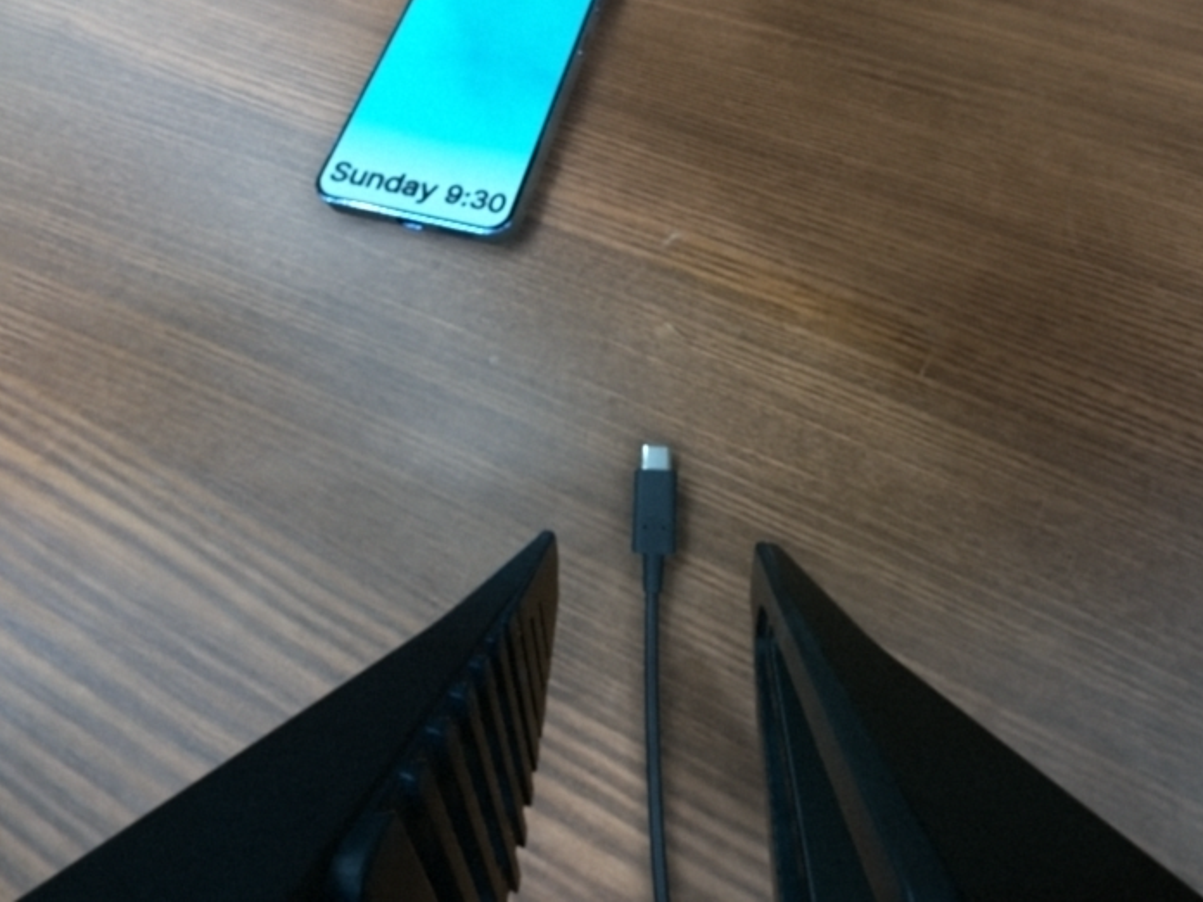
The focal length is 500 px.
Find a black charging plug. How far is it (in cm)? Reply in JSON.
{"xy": [647, 514], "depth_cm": 13.2}
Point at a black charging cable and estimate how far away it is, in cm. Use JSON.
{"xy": [652, 714], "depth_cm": 12.0}
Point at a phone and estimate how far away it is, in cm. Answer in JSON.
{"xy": [415, 135], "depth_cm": 17.0}
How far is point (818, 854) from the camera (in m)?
0.065
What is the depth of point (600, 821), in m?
0.118
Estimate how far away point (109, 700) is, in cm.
12.9
